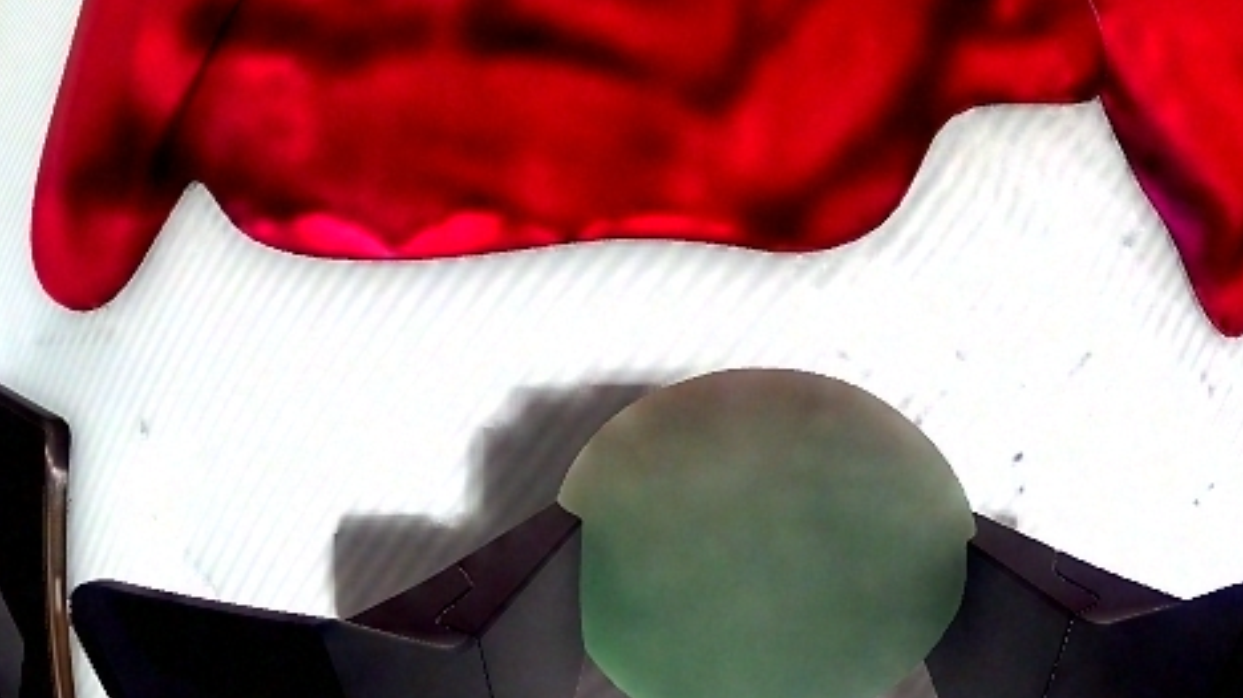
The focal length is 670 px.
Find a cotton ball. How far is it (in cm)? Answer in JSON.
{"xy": [776, 484], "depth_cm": 8.2}
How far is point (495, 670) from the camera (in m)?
0.06
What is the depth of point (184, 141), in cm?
15.7
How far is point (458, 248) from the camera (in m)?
0.17
